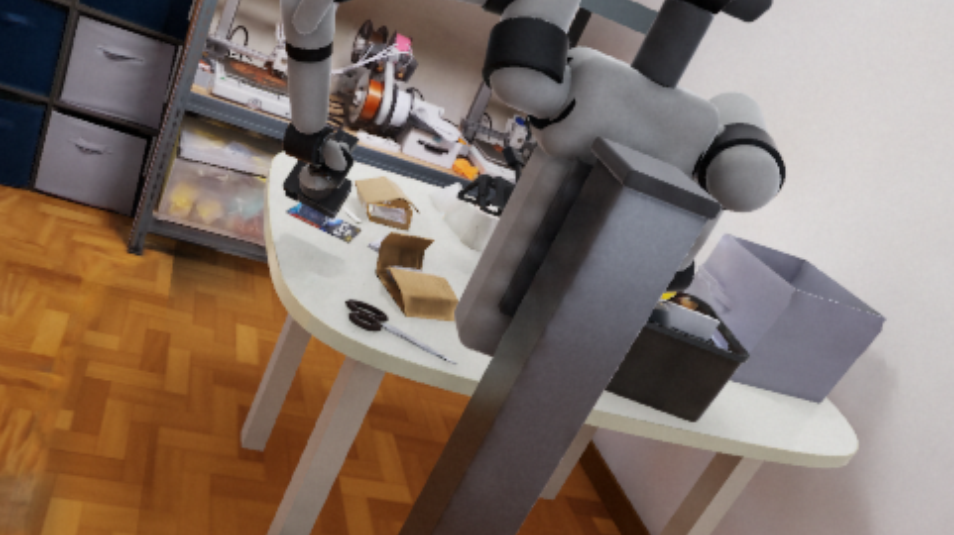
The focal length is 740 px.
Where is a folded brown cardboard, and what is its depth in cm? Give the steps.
Location: (405, 252)
Opposite edges: (393, 231), (429, 318)
Size in pixels = sqrt((429 - 393)^2 + (318 - 231)^2) = 94 px
Physical size ≈ 17.6 cm
Depth = focal length * physical size / size in pixels = 740 * 17.6 / 94 = 138.6 cm
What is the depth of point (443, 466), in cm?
97.4
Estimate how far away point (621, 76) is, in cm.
86.2
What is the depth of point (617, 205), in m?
0.763
